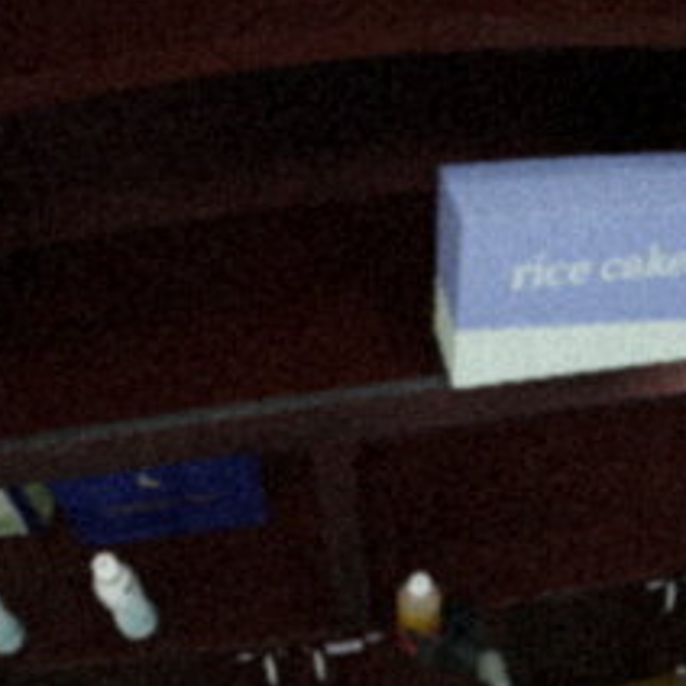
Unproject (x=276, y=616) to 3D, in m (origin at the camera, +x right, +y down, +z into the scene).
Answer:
(-0.119, 0.466, 1.335)

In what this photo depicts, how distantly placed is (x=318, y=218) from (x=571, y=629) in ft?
2.989

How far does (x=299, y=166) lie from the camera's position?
1.147m

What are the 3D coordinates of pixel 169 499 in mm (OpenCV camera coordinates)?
(-308, 271, 1393)

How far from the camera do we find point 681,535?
138.7 centimetres

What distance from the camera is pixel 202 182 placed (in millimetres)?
1143

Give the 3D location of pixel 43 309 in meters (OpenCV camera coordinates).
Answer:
(-0.409, -0.053, 1.063)

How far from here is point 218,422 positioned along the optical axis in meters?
0.903

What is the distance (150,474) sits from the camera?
1.338 meters

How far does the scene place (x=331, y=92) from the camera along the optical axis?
1071mm

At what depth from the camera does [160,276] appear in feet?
3.576

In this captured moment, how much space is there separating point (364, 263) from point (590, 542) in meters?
0.703

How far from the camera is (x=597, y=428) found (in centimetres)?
158.7

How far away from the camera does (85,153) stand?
1.081 m
